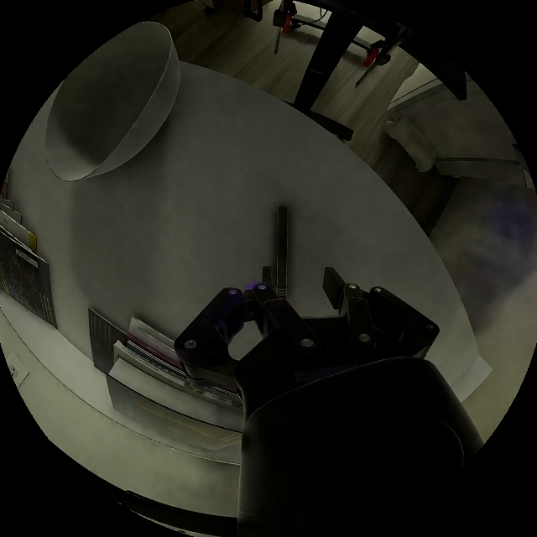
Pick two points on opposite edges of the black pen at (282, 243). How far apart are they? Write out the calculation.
Real size ≈ 8.3 cm
Edges: (281, 287), (283, 205)
Size in pixels = √((283 − 281)² + (287 − 205)²) = 82 px
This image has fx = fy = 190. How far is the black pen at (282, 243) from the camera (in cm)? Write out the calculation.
Depth = focal length × real size ÷ size in pixels = 190 × 8.3 ÷ 82 = 19.2 cm
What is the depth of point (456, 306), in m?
0.248
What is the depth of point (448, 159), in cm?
63.3
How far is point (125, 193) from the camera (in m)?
0.162
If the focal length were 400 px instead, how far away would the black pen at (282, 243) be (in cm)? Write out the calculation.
Depth = focal length × real size ÷ size in pixels = 400 × 8.3 ÷ 82 = 40.5 cm
